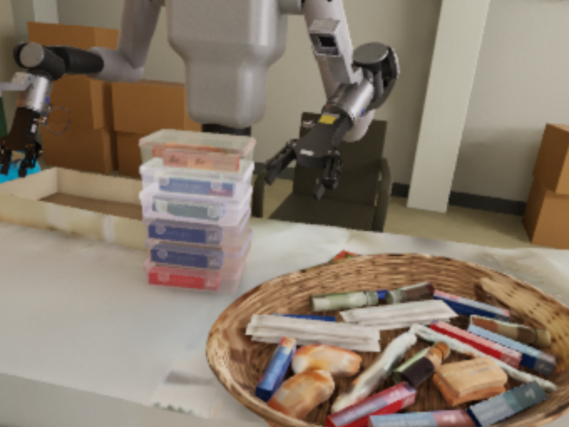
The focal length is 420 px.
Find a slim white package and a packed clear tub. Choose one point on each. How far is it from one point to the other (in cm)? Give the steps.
Slim white package: at (347, 317), depth: about 58.9 cm
Packed clear tub: at (206, 205), depth: about 64.2 cm
Gap across the image: about 25.9 cm
Depth gap = 64.2 - 58.9 = 5.3 cm
Total distance = sqrt(gap across the image^2 + depth gap^2) = sqrt(25.9^2 + 5.3^2) = 26.4 cm
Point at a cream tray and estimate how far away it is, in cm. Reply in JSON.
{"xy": [111, 205], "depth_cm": 103.1}
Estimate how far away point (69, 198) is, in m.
1.050
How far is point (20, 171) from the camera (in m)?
0.932
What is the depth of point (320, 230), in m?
0.995
